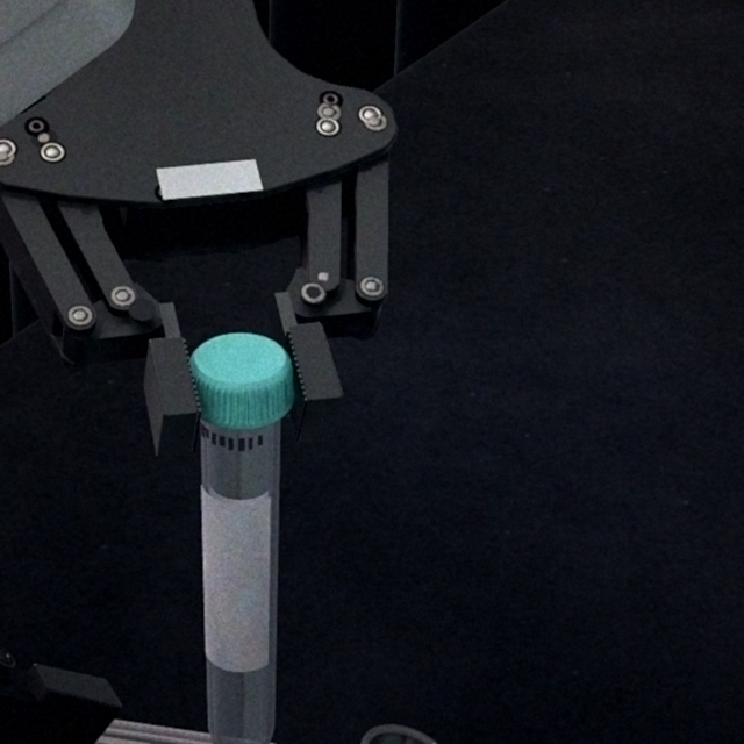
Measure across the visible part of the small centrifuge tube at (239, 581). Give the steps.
Actual size ≈ 1.6 cm
Edges: (203, 581), (277, 581)
Size in the image = 277 − 203 = 74 px
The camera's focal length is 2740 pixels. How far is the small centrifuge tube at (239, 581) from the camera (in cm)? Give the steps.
Distance = focal length × actual size ÷ size in the image = 2740 × 1.6 ÷ 74 = 59.2 cm
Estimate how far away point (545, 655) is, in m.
0.811
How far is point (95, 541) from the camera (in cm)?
84.7
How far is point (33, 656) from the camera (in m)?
0.801
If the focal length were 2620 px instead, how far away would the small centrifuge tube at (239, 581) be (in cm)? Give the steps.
Distance = focal length × actual size ÷ size in the image = 2620 × 1.6 ÷ 74 = 56.6 cm
